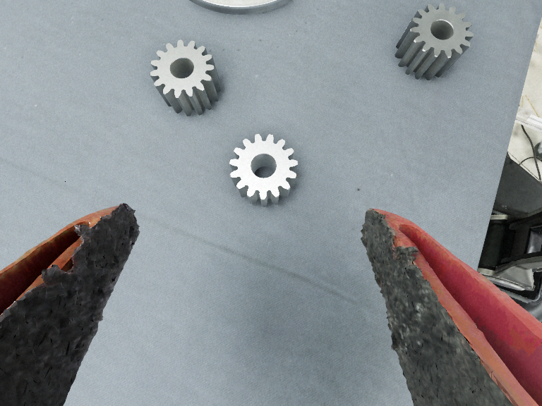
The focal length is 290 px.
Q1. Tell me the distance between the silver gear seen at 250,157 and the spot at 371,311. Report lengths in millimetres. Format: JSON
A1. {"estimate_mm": 124}

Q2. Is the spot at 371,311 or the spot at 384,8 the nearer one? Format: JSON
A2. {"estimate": "spot at 371,311"}

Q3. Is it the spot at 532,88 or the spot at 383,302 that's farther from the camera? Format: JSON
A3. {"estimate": "spot at 532,88"}

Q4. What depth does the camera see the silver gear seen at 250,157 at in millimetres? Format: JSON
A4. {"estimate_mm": 174}

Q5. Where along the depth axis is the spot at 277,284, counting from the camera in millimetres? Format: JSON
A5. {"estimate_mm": 185}

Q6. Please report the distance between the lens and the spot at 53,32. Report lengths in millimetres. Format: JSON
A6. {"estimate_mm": 220}

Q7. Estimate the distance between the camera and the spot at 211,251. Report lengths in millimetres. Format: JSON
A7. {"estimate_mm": 189}

